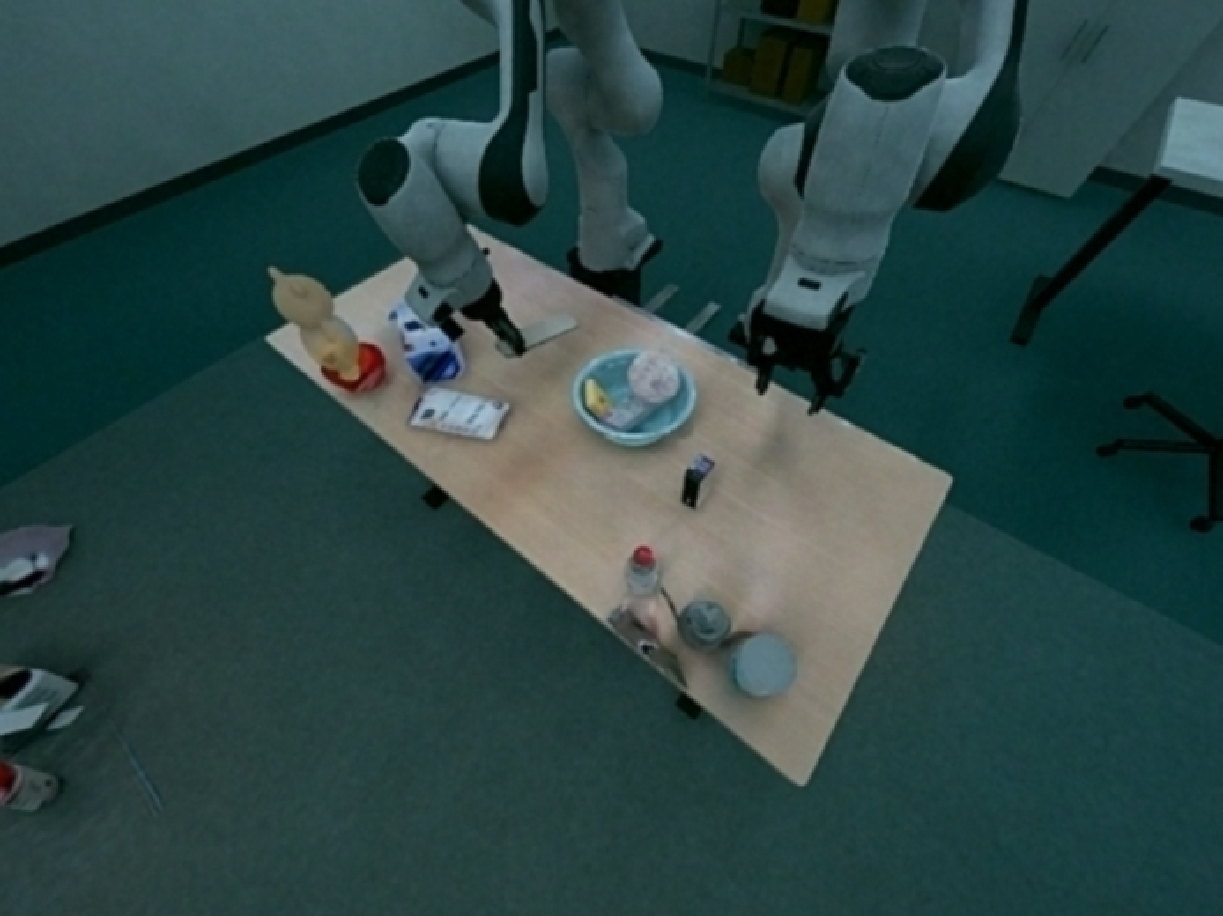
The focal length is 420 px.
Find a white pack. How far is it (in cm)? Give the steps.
Location: (478, 413)
Edges: (414, 405), (502, 419)
Apparent size = sqrt((502 - 414)^2 + (419 - 405)^2) = 89 px
True size: about 19.1 cm
Distance = focal length * true size / apparent size = 420 * 19.1 / 89 = 90.1 cm
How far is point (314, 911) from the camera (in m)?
1.042
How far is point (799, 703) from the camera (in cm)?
60.9
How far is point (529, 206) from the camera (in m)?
0.513
